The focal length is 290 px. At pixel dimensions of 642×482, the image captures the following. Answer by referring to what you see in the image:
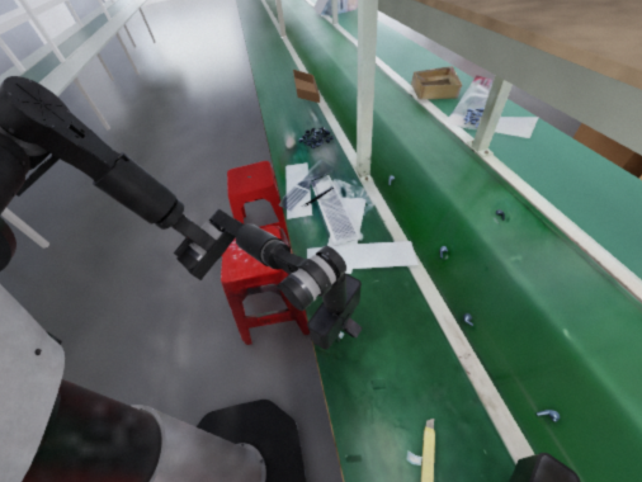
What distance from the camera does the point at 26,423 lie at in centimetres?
28.0

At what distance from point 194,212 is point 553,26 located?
226.7cm

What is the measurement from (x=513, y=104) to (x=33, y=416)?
1.708 metres

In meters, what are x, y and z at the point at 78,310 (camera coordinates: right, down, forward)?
(-1.576, 0.434, 1.719)

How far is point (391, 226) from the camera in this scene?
3.059 feet

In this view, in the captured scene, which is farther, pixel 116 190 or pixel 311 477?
pixel 311 477

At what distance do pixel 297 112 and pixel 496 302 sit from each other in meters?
1.219

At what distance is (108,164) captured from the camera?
1.576 feet

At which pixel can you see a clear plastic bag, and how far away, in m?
[329,206], 1.008 m

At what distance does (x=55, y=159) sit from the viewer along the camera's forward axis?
0.455 m

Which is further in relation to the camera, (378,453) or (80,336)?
(80,336)

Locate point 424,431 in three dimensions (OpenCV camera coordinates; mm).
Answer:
(187, 359, 589)

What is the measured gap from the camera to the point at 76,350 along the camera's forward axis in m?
1.548

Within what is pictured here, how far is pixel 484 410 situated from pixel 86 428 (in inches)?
26.91

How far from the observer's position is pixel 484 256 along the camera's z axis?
0.849 meters

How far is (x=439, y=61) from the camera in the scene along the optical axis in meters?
1.697

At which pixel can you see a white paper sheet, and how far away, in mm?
(378, 256), 858 mm

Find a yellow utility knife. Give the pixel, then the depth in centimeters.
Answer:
(426, 464), 55.6 centimeters

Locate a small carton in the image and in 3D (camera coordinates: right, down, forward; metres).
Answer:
[444, 76], at (0.597, -0.835, 1.527)

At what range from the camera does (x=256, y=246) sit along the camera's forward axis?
0.548m

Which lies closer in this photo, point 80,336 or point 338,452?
point 338,452
